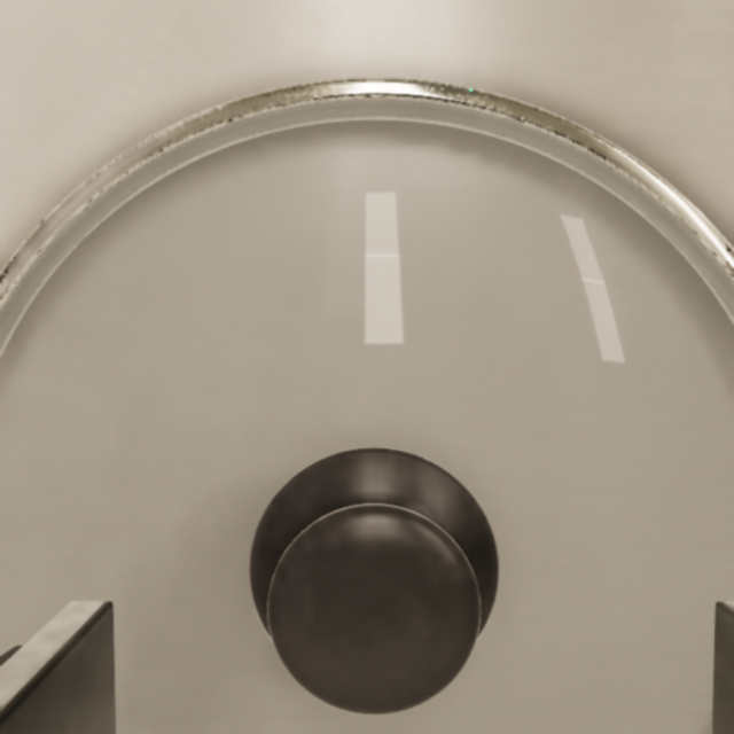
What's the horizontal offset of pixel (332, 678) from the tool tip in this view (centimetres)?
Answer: 1.4 centimetres left
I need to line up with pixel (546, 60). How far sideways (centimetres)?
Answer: 4.2 centimetres right
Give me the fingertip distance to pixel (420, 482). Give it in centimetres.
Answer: about 4.8 centimetres
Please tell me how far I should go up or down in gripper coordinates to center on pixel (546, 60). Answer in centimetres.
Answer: 12.2 centimetres up
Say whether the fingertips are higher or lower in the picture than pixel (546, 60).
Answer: lower
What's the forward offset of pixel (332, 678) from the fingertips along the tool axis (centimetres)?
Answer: about 2.2 centimetres
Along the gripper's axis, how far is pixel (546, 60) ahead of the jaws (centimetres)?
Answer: about 7.9 centimetres
